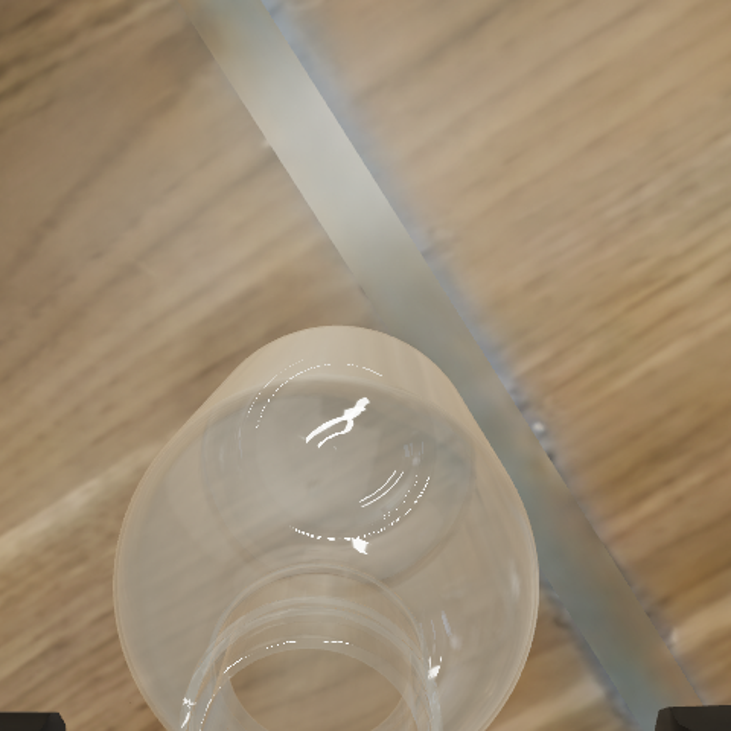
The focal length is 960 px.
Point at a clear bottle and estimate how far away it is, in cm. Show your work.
Location: (259, 509)
Edges: (122, 528), (531, 528)
Size in pixels = 531 − 122 = 409 px
Actual size ≈ 5.5 cm
Depth = focal length × actual size / size in pixels = 960 × 5.5 / 409 = 12.9 cm
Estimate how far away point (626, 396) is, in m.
0.23
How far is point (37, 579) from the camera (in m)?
0.24
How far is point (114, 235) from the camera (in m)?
0.23
